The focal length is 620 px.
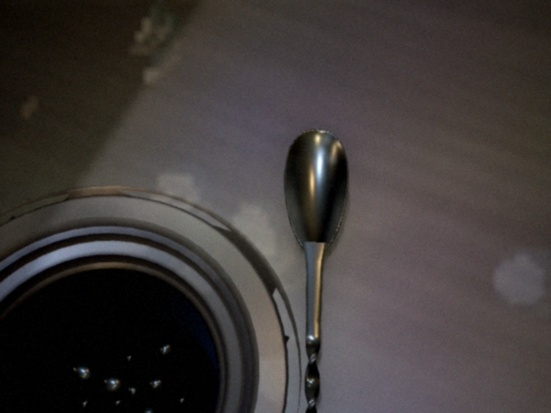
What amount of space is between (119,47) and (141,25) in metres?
0.01

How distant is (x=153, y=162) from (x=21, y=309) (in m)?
0.06

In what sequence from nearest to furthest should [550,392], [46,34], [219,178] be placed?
[550,392] → [219,178] → [46,34]

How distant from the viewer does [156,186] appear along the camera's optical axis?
0.19 metres

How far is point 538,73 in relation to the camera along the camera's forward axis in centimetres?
21.4

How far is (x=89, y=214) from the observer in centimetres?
18.7

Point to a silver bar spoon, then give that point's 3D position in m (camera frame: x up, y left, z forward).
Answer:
(306, 168), at (0.012, -0.009, 0.192)

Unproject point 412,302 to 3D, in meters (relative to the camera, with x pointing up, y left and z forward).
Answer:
(-0.027, -0.039, 0.177)

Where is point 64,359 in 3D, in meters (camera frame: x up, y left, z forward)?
(-0.054, 0.074, 0.219)

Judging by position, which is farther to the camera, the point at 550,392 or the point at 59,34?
the point at 59,34

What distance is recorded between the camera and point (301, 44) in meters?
0.22

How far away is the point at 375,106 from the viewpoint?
208mm

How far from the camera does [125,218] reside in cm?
18.7

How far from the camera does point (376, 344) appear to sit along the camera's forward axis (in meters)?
0.17

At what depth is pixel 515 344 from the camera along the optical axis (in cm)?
17.1

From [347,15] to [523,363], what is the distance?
0.431 feet

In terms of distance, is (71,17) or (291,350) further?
(71,17)

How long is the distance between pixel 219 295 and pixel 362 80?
0.290 ft
